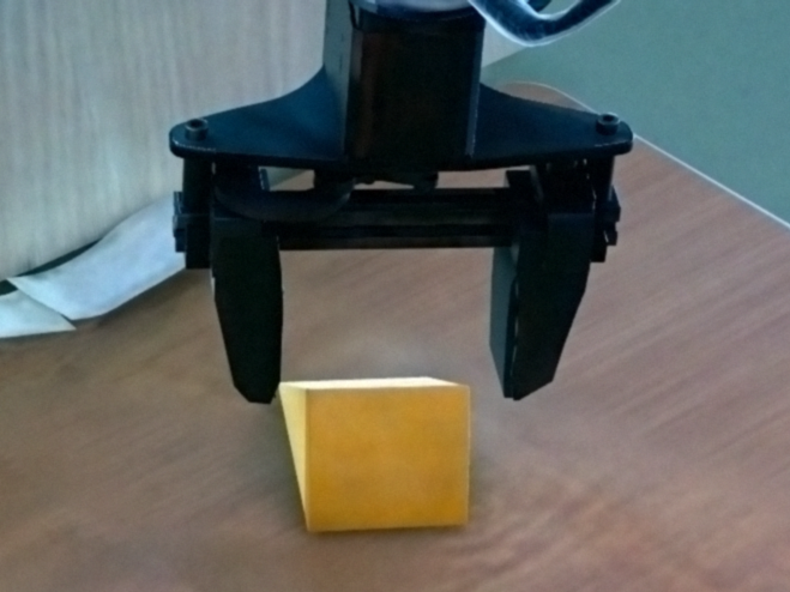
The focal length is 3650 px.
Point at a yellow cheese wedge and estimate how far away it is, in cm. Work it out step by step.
Location: (344, 475)
Edge pixels: (293, 457), (468, 450)
Span in pixels = √((468 − 293)² + (457 − 450)²) = 175 px
Physical span ≈ 4.2 cm
Depth = focal length × physical span / span in pixels = 3650 × 4.2 / 175 = 87.6 cm
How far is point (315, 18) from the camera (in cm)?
94.3
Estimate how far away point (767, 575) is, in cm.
82.9
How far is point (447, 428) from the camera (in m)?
0.827
